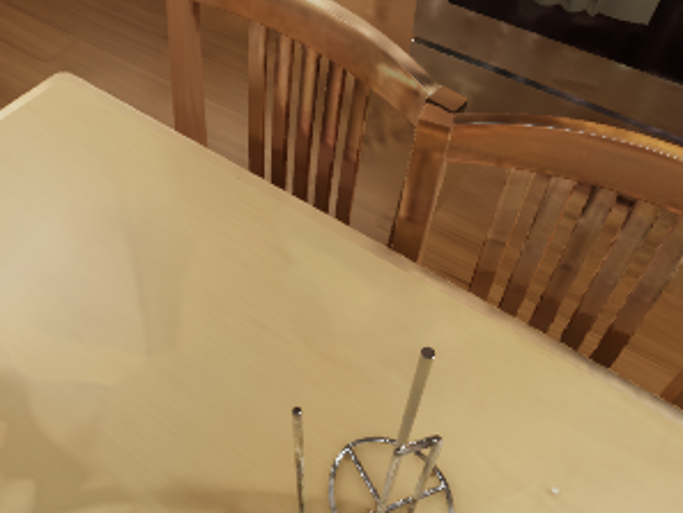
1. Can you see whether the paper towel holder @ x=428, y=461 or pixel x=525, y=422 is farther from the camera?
pixel x=525, y=422
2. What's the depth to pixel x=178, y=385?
Pixel x=178, y=385 sits about 0.591 m away.
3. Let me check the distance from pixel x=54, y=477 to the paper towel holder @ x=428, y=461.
Somewhere around 0.337 m.
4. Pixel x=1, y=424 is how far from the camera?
0.563 m, roughly.
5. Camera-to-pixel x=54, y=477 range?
Pixel x=54, y=477 sits about 0.538 m away.
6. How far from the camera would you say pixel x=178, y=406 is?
About 0.579 m.
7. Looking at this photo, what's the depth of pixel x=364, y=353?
The camera is 0.617 m from pixel x=364, y=353.
